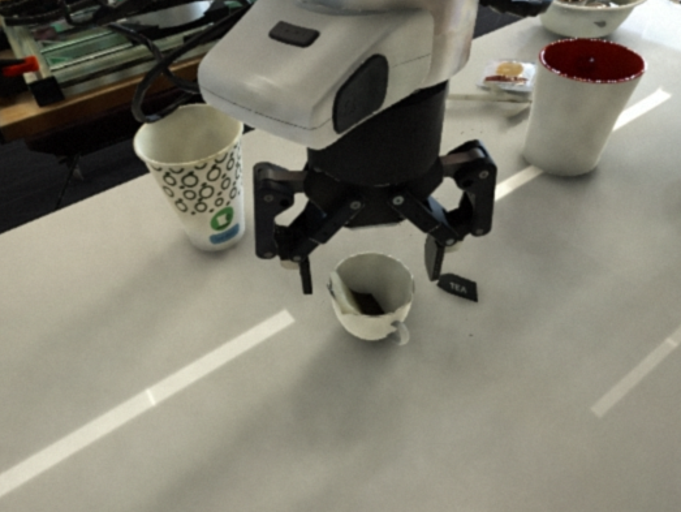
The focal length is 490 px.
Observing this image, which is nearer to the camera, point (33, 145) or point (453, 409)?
point (453, 409)

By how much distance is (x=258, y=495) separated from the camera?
0.311 meters

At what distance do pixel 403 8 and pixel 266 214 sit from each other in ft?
0.464

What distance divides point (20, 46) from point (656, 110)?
921mm

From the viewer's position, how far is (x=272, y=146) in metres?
0.565

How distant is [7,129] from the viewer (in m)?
0.664

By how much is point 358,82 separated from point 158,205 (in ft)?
1.241

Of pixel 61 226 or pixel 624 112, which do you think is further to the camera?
pixel 624 112

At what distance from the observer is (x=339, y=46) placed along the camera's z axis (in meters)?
0.175

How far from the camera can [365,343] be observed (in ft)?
1.260

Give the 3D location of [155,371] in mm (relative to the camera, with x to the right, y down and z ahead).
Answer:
(-141, 87, 369)

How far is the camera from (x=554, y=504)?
30.8cm

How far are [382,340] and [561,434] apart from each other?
0.132 meters

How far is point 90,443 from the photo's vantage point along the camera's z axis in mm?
333

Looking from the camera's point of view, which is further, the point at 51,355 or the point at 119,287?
the point at 119,287

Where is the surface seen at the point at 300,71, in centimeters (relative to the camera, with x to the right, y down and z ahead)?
(-1.5, -6.7, 17.2)

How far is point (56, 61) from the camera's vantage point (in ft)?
2.363

